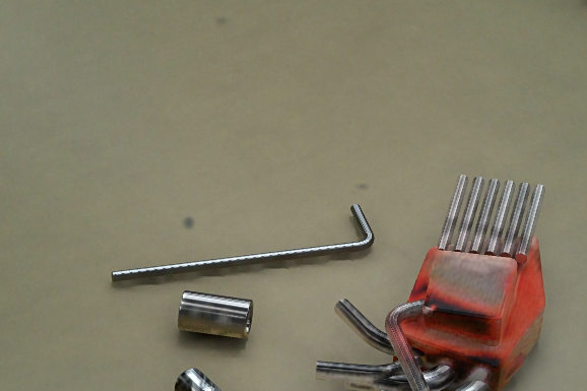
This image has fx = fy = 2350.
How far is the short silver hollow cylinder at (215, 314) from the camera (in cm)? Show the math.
Real size ≈ 2.7 cm
Edges: (178, 309), (251, 319)
Size in the image = √((251 - 178)² + (319 - 309)²) = 74 px
Depth = focal length × real size / size in the image = 2350 × 2.7 / 74 = 85.7 cm
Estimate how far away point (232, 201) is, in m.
0.88
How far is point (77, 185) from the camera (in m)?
0.88
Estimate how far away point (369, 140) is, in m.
0.92
